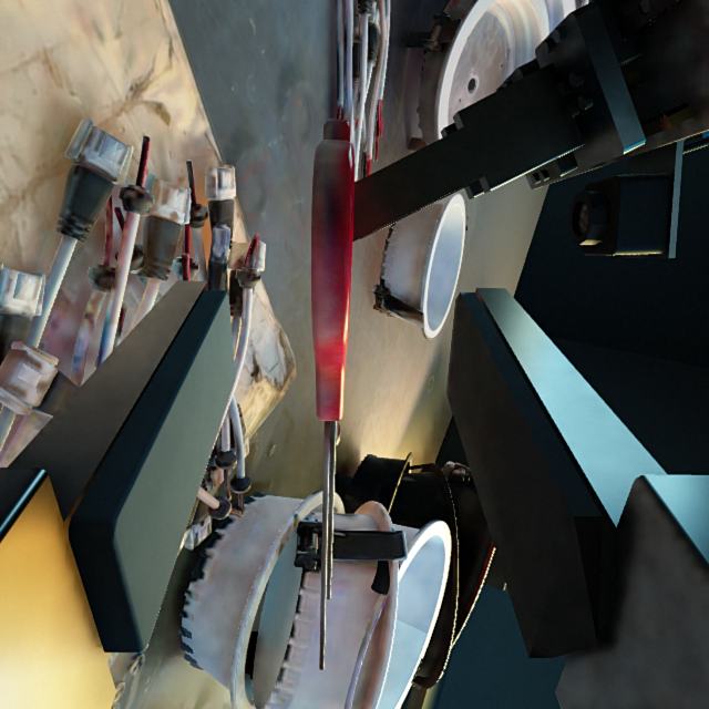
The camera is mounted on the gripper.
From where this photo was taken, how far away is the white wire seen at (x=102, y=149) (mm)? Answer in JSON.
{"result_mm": 157}
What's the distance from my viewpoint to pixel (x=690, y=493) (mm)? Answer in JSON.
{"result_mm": 33}
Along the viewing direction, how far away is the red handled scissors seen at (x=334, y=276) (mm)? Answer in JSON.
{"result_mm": 97}
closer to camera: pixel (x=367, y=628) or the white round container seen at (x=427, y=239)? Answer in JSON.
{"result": "pixel (x=367, y=628)"}
